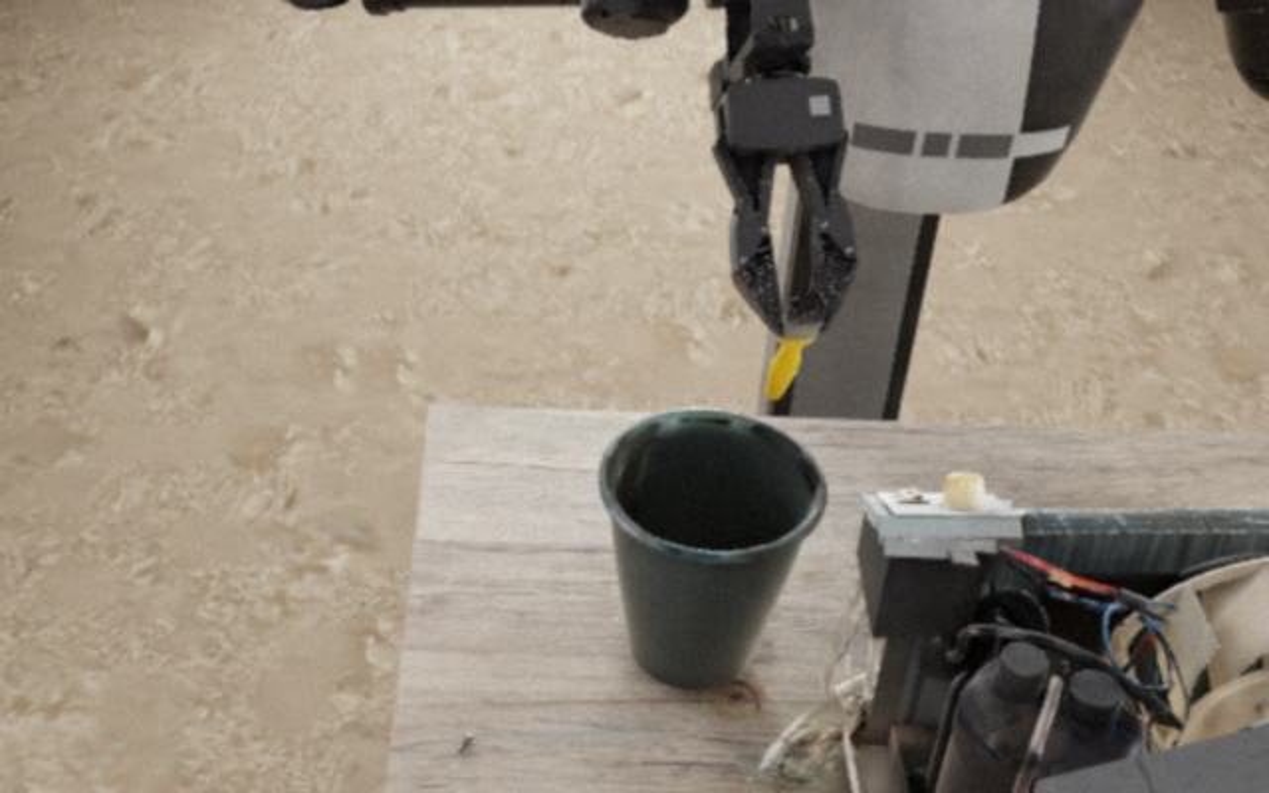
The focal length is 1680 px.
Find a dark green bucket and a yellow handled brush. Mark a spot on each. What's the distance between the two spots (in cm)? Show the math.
Dark green bucket: at (692, 552), depth ≈ 121.2 cm
Yellow handled brush: at (804, 328), depth ≈ 115.8 cm
Difference in the image plane ≈ 17.6 cm
Depth difference = 121.2 - 115.8 = 5.4 cm
Distance = sqrt(difference in the image plane^2 + depth difference^2) = sqrt(17.6^2 + 5.4^2) = 18.4 cm
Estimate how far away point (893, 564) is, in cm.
109.6
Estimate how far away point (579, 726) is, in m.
1.32
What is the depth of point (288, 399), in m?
2.78
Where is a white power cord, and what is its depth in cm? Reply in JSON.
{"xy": [859, 587], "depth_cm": 124.9}
